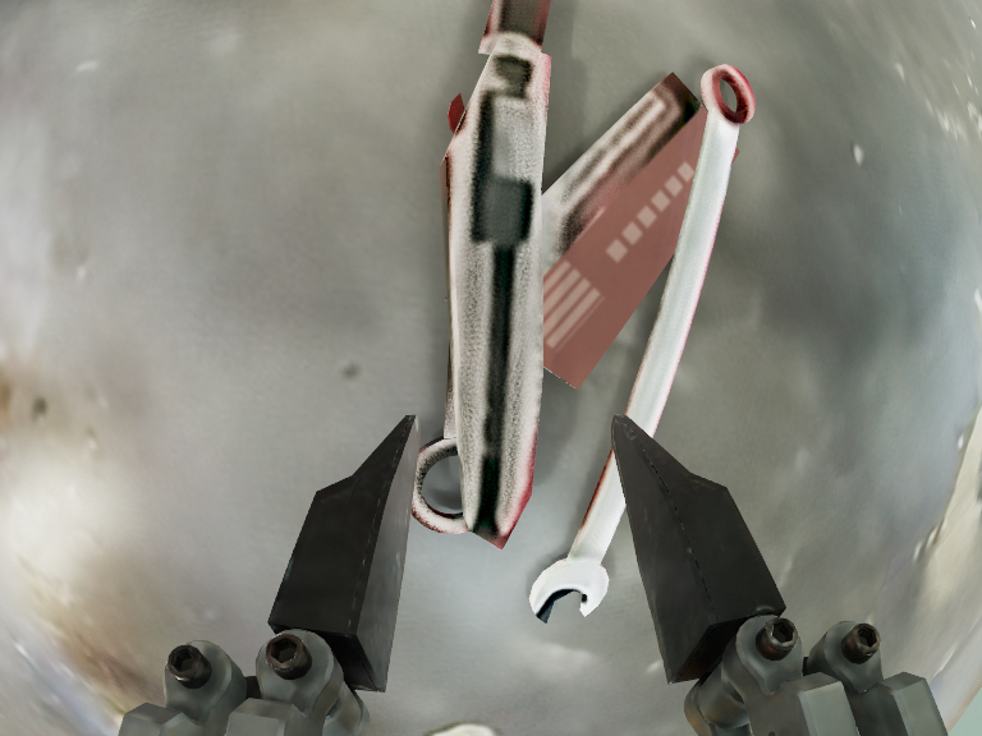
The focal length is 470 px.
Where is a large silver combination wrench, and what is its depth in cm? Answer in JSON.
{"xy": [689, 274], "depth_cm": 14.3}
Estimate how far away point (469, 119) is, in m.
0.106
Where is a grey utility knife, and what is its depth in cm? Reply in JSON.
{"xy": [515, 87], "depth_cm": 10.7}
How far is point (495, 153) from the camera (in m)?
0.109
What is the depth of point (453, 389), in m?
0.128
